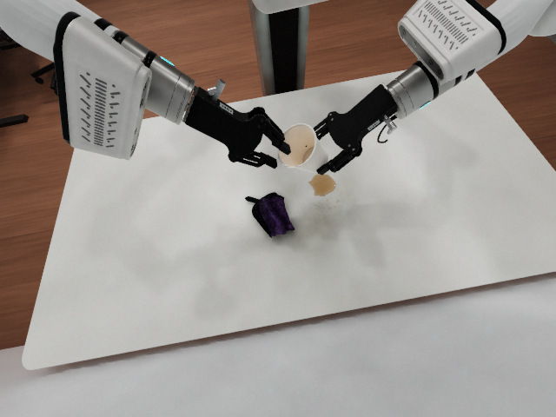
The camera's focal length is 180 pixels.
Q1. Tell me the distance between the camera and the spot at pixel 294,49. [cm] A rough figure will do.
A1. approx. 63 cm

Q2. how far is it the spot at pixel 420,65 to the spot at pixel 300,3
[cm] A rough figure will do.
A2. approx. 33 cm

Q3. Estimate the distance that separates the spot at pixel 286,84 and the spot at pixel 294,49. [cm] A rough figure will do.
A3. approx. 12 cm

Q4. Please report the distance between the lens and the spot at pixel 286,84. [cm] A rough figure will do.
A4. approx. 74 cm

